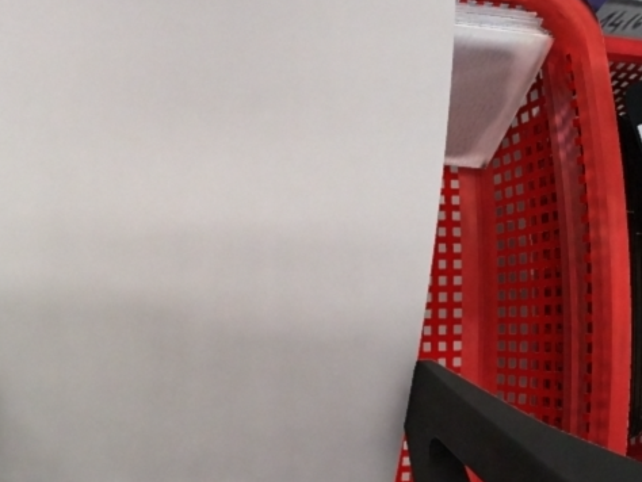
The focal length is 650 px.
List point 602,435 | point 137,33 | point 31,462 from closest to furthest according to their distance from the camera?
1. point 137,33
2. point 31,462
3. point 602,435

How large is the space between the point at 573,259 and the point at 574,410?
0.202 ft

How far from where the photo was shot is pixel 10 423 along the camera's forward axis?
4.18 inches

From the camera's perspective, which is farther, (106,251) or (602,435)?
(602,435)

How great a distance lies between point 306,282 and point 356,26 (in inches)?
1.64

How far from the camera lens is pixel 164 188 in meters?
0.097

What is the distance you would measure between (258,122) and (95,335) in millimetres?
45

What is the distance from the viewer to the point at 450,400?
0.326ft

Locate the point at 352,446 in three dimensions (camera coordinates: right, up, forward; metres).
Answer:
(0.007, -0.039, 0.120)

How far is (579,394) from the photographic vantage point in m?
0.251

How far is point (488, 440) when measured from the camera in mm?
87

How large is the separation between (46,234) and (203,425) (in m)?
0.044

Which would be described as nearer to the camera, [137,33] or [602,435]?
[137,33]

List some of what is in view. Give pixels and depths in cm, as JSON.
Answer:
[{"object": "white rectangular sheet", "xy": [107, 294], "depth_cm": 10.1}]

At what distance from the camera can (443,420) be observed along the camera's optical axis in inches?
4.00

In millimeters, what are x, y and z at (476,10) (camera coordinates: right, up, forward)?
(67, 93, 253)

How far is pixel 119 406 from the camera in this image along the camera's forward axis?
0.108 m

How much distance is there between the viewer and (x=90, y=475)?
4.43 inches
